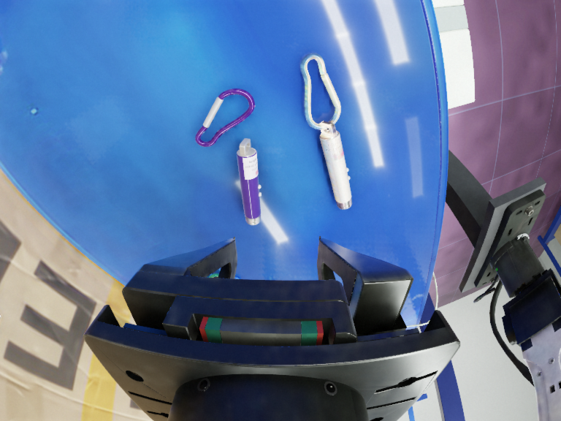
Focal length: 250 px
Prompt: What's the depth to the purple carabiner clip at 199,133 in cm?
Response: 14.4 centimetres.

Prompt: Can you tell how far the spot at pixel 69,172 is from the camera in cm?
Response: 15.7 centimetres.

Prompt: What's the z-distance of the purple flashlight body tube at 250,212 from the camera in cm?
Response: 18.0 centimetres.

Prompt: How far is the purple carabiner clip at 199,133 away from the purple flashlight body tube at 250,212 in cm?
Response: 6.8 centimetres.

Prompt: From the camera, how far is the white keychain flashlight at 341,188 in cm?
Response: 16.8 centimetres.

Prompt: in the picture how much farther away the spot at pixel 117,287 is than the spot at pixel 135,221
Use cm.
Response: 7.7 centimetres.

